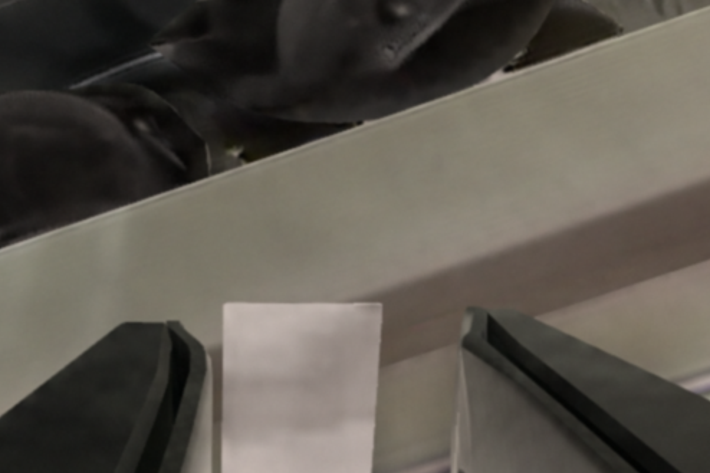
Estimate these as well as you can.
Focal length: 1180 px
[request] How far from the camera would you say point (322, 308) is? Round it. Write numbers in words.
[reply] Nine centimetres
